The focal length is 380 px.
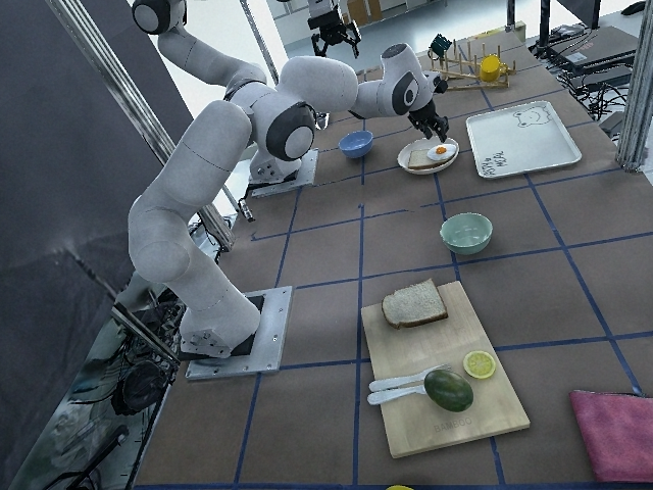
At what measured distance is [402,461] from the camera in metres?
0.669

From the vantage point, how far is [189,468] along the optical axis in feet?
2.584

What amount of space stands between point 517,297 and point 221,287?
0.651 meters

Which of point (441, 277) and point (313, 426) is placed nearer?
point (313, 426)

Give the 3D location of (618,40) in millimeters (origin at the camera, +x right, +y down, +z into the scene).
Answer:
(1146, -802, 1500)

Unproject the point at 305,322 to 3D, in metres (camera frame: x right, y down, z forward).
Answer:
(-0.053, 0.194, 0.963)

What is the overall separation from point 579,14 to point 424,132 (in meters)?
0.930

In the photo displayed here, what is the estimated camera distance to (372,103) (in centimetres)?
100.6

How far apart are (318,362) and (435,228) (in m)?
0.481

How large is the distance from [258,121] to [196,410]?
65.6cm

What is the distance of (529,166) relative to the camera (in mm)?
1099

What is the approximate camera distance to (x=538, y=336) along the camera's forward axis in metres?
0.748

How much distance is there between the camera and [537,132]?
1.201 meters

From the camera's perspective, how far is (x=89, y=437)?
178.5cm

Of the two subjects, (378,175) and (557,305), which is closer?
(557,305)

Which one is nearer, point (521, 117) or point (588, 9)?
point (521, 117)

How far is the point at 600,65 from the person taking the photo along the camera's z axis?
1.441 metres
